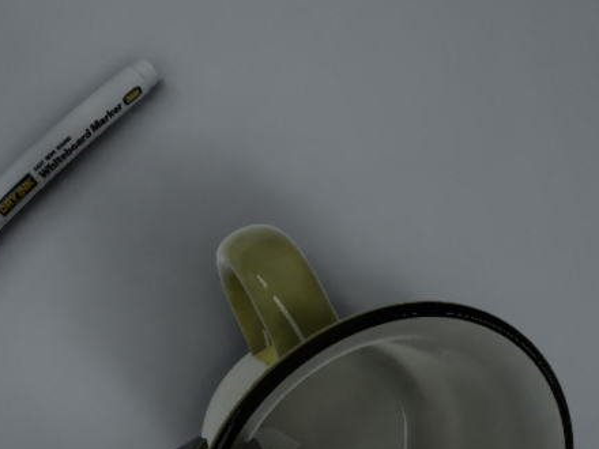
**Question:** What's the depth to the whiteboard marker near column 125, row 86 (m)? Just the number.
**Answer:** 0.16

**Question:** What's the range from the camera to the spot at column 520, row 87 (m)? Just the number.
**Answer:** 0.23

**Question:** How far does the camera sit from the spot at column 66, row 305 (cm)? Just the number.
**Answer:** 16

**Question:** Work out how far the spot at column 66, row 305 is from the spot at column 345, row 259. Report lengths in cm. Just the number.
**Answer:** 11

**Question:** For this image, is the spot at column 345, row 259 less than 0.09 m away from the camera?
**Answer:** No

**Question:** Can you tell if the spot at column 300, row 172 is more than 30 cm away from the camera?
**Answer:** No

